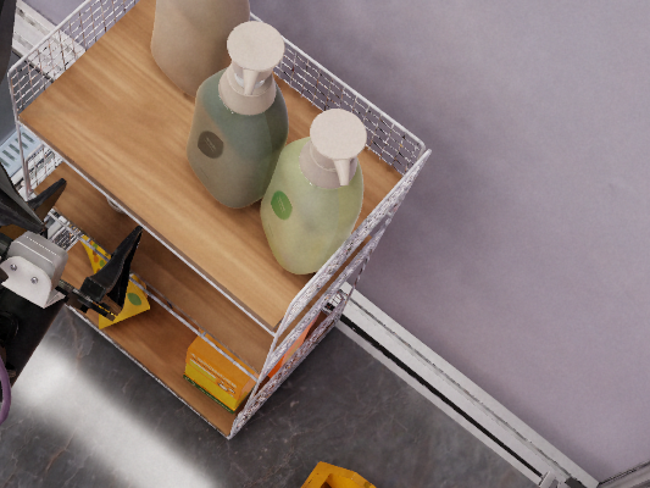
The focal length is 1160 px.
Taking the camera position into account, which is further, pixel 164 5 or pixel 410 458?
pixel 410 458

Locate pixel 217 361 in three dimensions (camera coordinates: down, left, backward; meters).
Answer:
(0.125, 0.114, -1.237)

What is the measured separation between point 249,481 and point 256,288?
423 millimetres

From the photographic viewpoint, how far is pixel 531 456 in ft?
4.693

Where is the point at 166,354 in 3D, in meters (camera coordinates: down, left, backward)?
(0.128, 0.185, -1.351)

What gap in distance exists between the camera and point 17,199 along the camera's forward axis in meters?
0.823

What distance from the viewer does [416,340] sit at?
146.3 centimetres

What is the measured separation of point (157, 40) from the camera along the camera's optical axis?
1003 mm

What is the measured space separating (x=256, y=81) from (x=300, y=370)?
2.039ft

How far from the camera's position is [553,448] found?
56.65 inches

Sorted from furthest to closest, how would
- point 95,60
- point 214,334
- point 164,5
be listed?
point 214,334 > point 95,60 > point 164,5

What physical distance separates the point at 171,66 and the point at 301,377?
49.6 centimetres

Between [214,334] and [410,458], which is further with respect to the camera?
[410,458]

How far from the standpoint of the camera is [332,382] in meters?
1.383

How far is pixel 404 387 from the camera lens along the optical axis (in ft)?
4.577

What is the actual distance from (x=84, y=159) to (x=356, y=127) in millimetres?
276

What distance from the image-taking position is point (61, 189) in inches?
43.13
